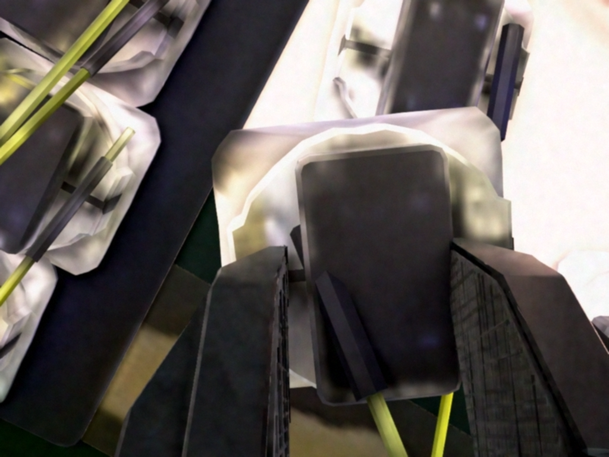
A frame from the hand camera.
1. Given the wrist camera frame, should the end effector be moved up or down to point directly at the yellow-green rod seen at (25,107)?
Up
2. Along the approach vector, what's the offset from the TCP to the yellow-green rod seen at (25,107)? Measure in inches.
1.0 inches
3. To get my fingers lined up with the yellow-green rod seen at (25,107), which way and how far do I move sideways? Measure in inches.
2.3 inches to the left
